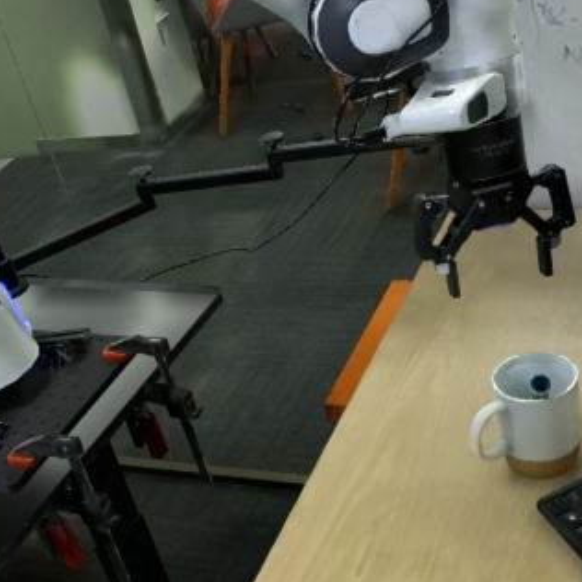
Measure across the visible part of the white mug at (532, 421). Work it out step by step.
Actual size ≈ 13.5 cm
Edge pixels: (512, 471), (559, 355)
Size in pixels = √((559 - 512)² + (471 - 355)²) = 125 px
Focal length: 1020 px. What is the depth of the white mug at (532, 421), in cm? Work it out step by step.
Distance from the camera = focal length · actual size / size in pixels = 1020 · 13.5 / 125 = 110.2 cm
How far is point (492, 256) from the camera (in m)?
1.500
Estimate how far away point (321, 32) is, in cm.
87.7
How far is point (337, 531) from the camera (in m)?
1.116
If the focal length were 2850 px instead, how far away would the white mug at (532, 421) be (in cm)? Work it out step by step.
Distance from the camera = focal length · actual size / size in pixels = 2850 · 13.5 / 125 = 307.8 cm
